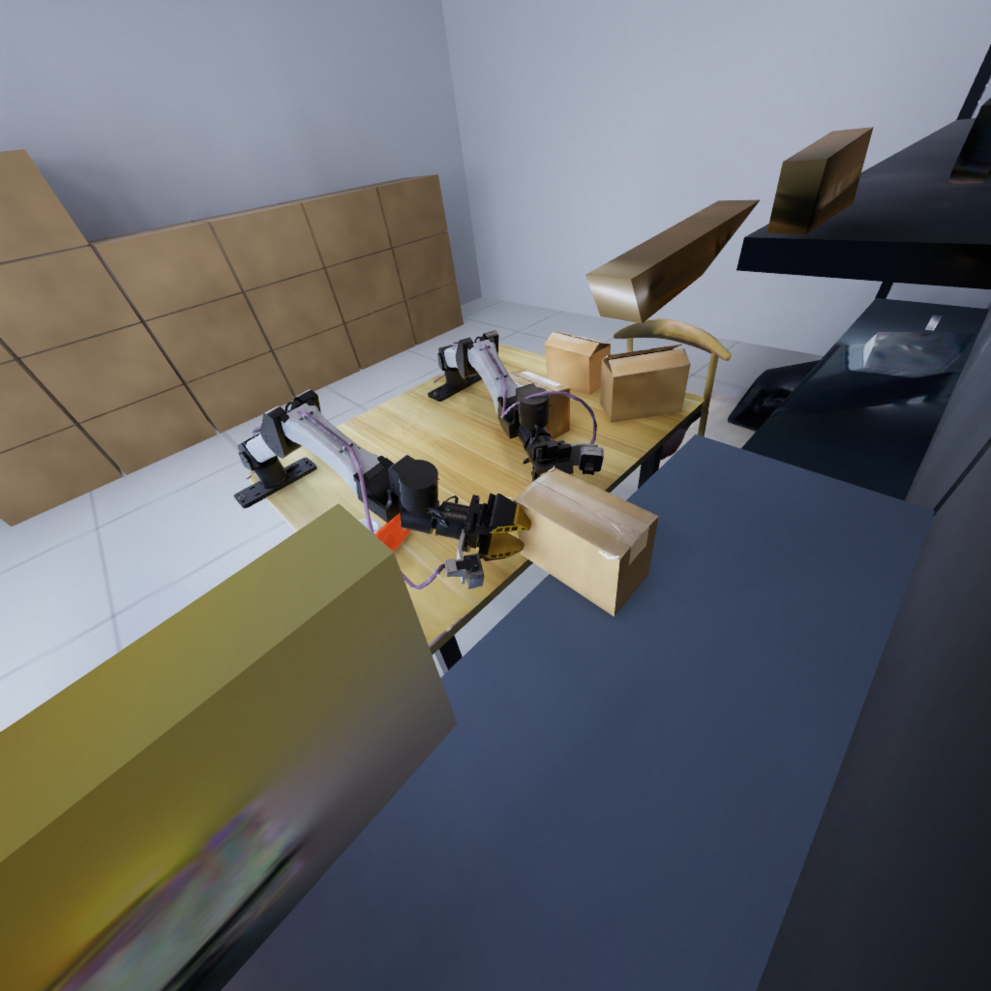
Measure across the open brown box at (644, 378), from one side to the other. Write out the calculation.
Actual size ≈ 17.3 cm
Edge pixels: (640, 350), (650, 416)
Apparent size = sqrt((650 - 640)^2 + (416 - 350)^2) = 67 px
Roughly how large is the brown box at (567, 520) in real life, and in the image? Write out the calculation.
Actual size ≈ 23.5 cm
Edge pixels: (522, 490), (648, 574)
Apparent size = sqrt((648 - 522)^2 + (574 - 490)^2) = 151 px
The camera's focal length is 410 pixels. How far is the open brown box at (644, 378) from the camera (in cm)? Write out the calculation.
Depth = focal length * actual size / apparent size = 410 * 17.3 / 67 = 105.9 cm
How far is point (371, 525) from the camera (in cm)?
63.5
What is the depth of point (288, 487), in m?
1.043
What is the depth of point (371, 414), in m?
1.281
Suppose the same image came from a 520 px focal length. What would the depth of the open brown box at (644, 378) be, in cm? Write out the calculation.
Depth = focal length * actual size / apparent size = 520 * 17.3 / 67 = 134.3 cm
